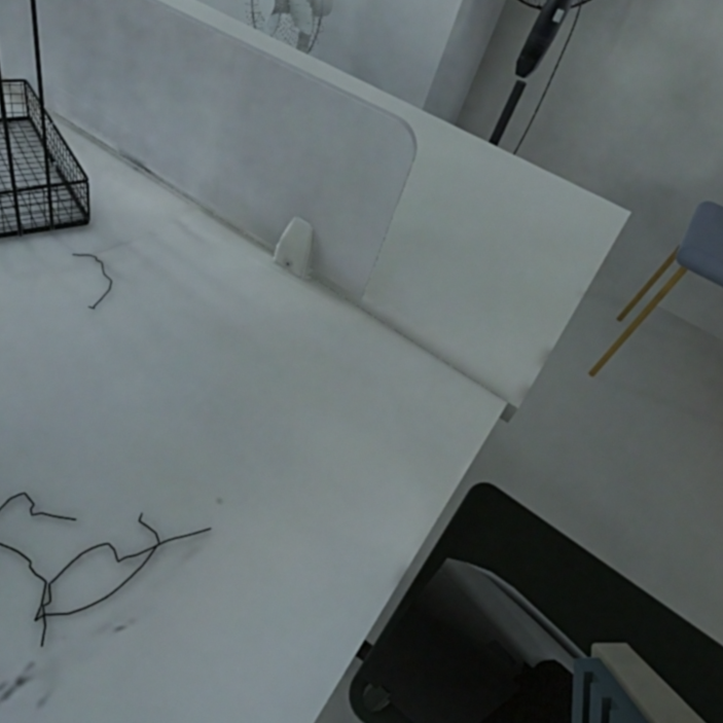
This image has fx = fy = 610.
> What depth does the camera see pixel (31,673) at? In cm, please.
The camera is 36.3 cm from pixel (31,673).
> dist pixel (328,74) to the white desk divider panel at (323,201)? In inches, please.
That's roughly 25.6 in.
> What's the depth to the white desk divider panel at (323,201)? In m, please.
Depth: 0.633 m.
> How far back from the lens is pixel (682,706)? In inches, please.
2.8 in from the camera.
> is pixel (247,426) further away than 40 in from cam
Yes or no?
No.
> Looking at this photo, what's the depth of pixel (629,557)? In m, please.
Pixel (629,557) sits about 1.529 m away.
